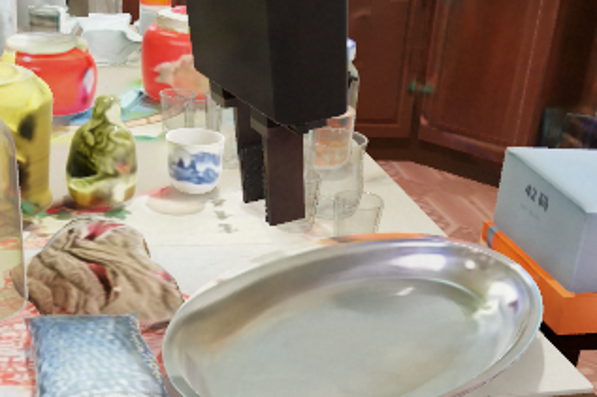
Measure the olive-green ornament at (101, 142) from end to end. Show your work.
True span ≈ 11.2 cm
Edges: (101, 94), (101, 206)
Span in pixels = 206 − 94 = 112 px
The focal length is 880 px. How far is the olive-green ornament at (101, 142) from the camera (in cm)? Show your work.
Depth = focal length × true span ÷ span in pixels = 880 × 11.2 ÷ 112 = 88.0 cm
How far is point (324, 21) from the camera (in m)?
0.443
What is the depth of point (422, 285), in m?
0.790
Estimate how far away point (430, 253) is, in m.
0.806
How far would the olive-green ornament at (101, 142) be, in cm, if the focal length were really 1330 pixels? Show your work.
Depth = focal length × true span ÷ span in pixels = 1330 × 11.2 ÷ 112 = 133.0 cm
